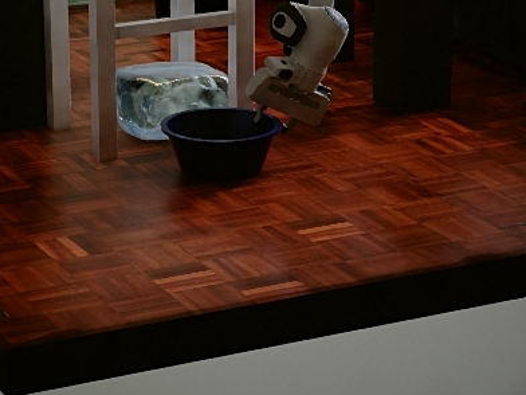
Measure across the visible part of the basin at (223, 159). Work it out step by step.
True span ≈ 21.9 cm
Edges: (170, 144), (270, 144)
Apparent span = 270 − 170 = 100 px
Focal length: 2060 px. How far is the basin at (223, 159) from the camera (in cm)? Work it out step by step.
Depth = focal length × true span / apparent span = 2060 × 21.9 / 100 = 451.1 cm
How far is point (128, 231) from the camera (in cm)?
421.6
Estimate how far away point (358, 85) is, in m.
5.252
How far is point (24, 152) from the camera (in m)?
4.739
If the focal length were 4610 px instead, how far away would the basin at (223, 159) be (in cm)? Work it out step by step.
Depth = focal length × true span / apparent span = 4610 × 21.9 / 100 = 1009.6 cm
